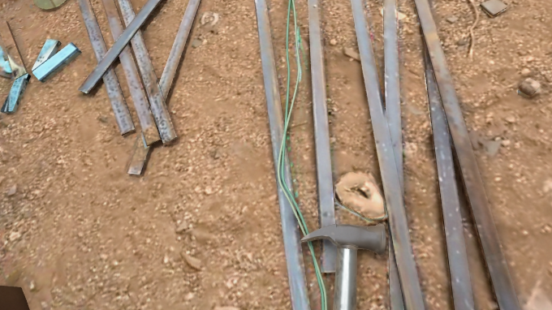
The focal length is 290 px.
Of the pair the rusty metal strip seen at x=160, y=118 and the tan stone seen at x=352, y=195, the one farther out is the rusty metal strip.
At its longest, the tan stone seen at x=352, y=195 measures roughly 2.4 in.
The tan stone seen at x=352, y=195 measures 1.6 in across.
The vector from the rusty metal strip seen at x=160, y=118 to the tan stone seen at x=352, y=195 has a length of 10.5 in.
